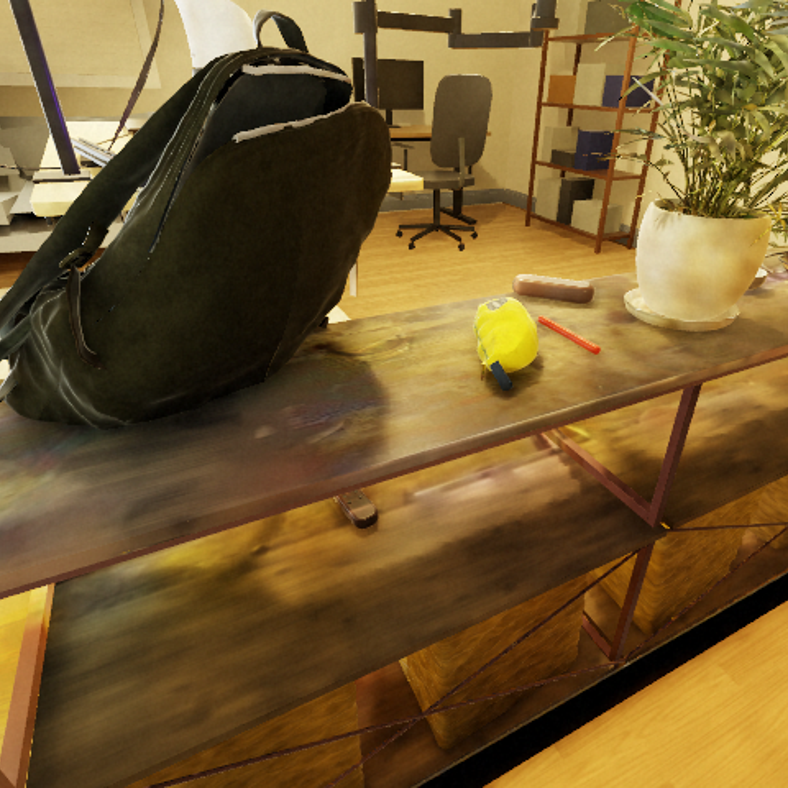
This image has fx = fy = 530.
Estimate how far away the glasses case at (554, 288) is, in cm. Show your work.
Real size ~ 13.7 cm
Endpoints: (512, 283), (594, 294)
Apparent size = sqrt((594 - 512)**2 + (294 - 283)**2) = 83 px
Depth = focal length * real size / apparent size = 530 * 13.7 / 83 = 87.5 cm
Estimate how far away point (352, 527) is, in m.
0.85
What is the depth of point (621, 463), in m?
1.00
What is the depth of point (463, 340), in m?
0.75
